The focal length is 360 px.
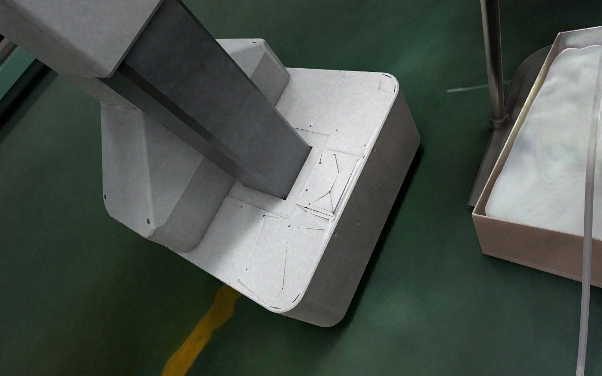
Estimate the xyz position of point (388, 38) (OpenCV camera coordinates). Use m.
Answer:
(0.262, -0.450, 1.087)

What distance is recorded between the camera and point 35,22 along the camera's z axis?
0.332 m

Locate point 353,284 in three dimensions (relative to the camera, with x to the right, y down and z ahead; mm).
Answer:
(107, 196, 733)

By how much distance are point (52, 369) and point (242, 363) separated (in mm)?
747

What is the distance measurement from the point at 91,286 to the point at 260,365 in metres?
0.762

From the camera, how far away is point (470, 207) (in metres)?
0.742

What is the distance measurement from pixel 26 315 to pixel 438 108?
1.603 meters

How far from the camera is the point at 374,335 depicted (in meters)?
0.740

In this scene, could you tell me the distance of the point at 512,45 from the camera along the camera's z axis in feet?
2.876

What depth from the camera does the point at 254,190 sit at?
2.459 feet

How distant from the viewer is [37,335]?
127.7cm

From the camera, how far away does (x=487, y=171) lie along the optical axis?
74.5 cm

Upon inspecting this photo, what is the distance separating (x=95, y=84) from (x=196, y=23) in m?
0.257

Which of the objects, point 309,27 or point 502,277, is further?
point 309,27

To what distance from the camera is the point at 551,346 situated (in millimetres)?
601

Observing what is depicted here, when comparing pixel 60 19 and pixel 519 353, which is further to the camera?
pixel 519 353

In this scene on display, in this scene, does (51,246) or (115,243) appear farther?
(51,246)
